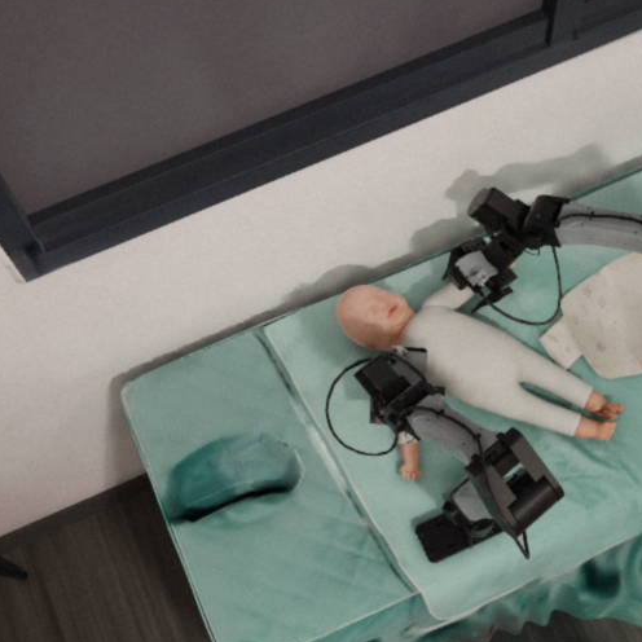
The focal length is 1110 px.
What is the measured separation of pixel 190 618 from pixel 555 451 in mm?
1041

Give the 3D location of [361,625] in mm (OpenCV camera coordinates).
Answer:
(69, 515, 1865)

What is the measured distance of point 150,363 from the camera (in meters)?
2.149

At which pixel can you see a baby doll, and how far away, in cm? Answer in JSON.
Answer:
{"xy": [483, 350], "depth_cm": 193.1}

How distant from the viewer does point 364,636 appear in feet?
6.206

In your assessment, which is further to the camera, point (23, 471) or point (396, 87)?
point (23, 471)

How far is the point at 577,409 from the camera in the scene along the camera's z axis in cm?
196.9

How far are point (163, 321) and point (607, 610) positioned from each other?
0.992 m

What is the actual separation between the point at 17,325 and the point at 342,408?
58.5 centimetres

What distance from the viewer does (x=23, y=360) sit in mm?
1945

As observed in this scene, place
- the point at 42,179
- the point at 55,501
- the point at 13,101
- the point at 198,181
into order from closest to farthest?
the point at 13,101 → the point at 42,179 → the point at 198,181 → the point at 55,501

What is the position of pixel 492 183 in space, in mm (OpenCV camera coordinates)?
(325, -261, 2096)

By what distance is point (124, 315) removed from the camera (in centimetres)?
195.4

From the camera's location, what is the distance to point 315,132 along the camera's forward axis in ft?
5.710

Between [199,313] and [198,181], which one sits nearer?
[198,181]

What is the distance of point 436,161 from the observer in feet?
6.372

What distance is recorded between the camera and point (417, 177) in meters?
1.964

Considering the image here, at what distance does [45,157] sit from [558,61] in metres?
0.841
